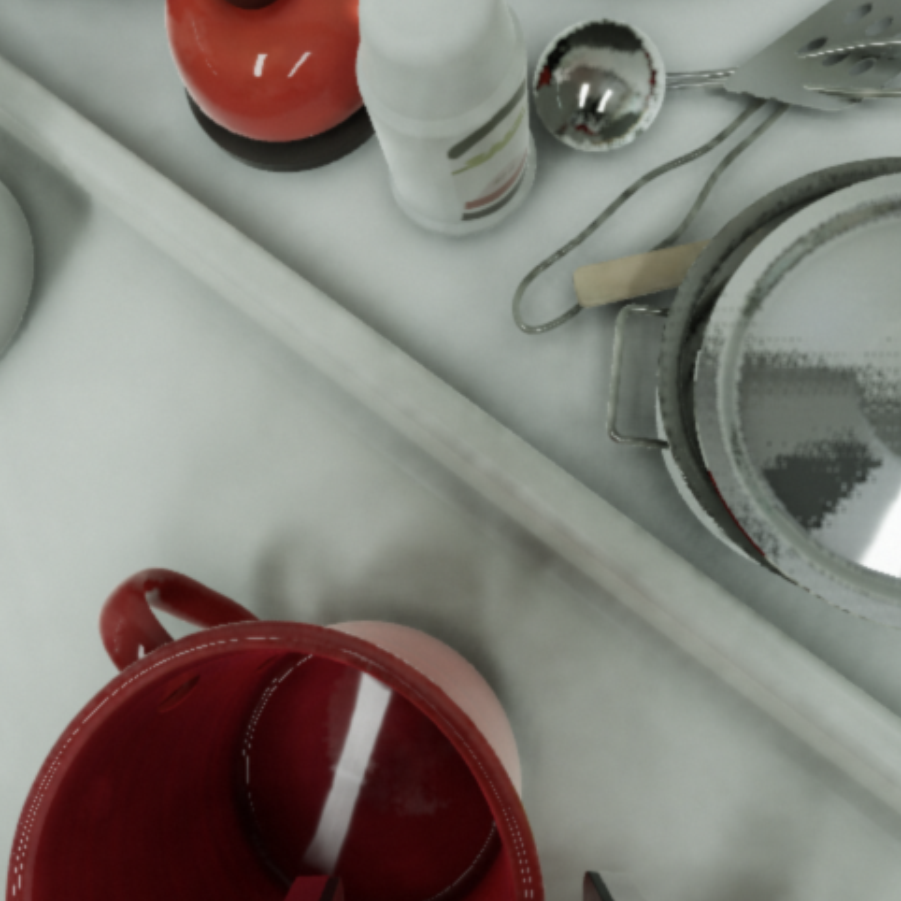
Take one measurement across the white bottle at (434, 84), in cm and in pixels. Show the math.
Real size ≈ 3.8 cm
Edge pixels: (360, 92), (526, 76)
Size in pixels = sqrt((526 - 360)^2 + (92 - 76)^2) = 167 px
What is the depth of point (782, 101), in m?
0.208
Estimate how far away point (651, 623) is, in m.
0.186
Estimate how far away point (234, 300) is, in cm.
20.9
